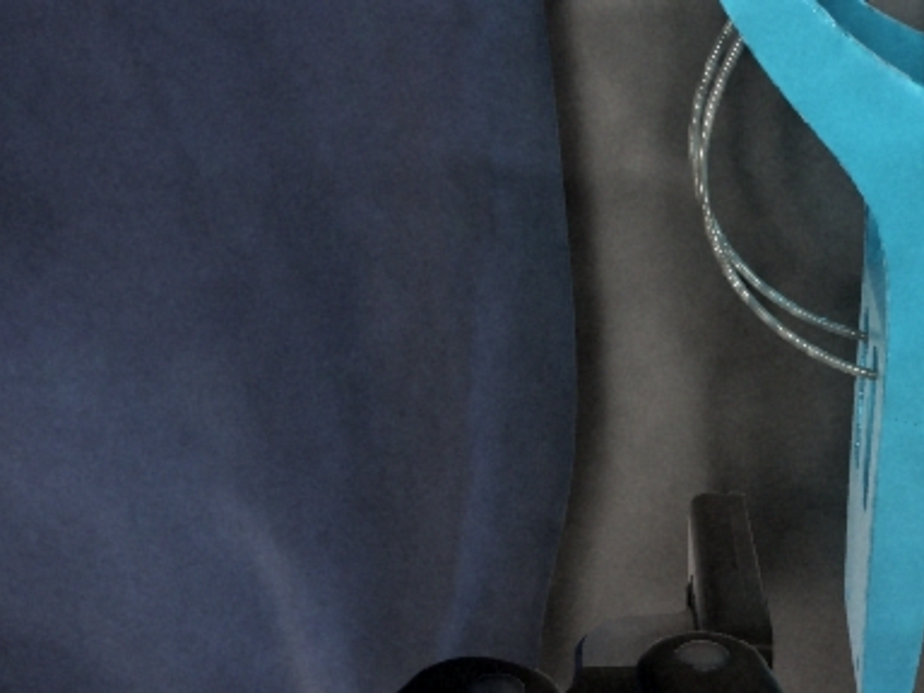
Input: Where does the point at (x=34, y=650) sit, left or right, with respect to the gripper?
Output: Left, judging by the image.
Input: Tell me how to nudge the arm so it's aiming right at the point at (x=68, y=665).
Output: That's 0.106 meters left and 0.020 meters down.
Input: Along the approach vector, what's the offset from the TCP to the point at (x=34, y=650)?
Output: Approximately 0.006 meters.
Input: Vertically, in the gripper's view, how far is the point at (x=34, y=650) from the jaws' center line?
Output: About 0.017 meters down.
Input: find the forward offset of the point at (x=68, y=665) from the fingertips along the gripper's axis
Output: 0.007 meters along the approach axis.
